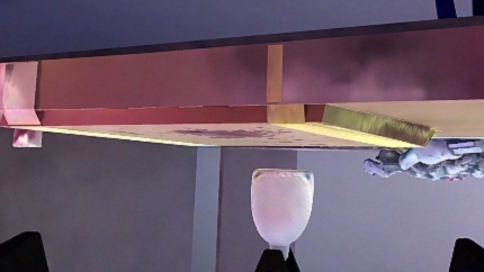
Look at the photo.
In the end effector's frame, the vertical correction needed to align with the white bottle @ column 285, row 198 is 16 centimeters down.
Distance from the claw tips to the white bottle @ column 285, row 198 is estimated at 28 centimeters.
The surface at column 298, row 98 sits 20 centimeters from the camera.
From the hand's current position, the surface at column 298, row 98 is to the right.
